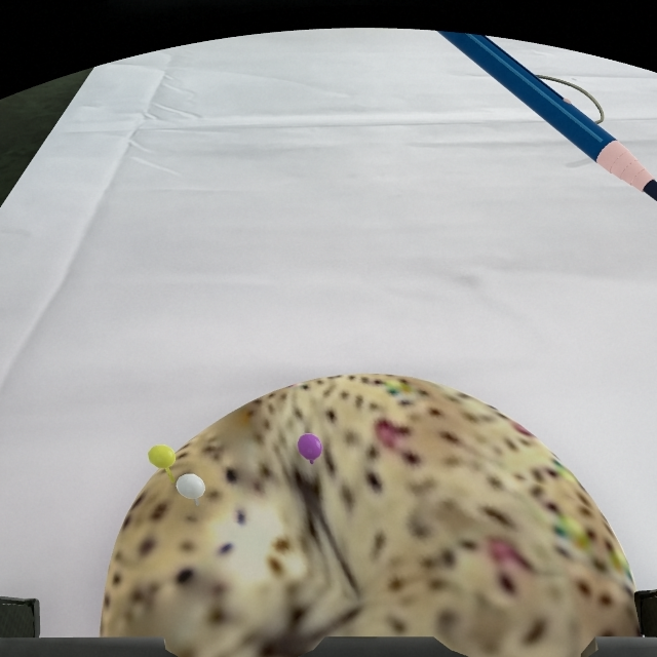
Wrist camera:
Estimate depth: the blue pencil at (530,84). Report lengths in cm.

19 cm

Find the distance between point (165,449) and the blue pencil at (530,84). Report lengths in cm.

14 cm

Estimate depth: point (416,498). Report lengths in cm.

11 cm

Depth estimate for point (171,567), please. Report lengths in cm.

10 cm

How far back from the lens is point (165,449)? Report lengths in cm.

11 cm

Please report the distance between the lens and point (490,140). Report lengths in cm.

25 cm

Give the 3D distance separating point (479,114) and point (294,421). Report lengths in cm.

18 cm

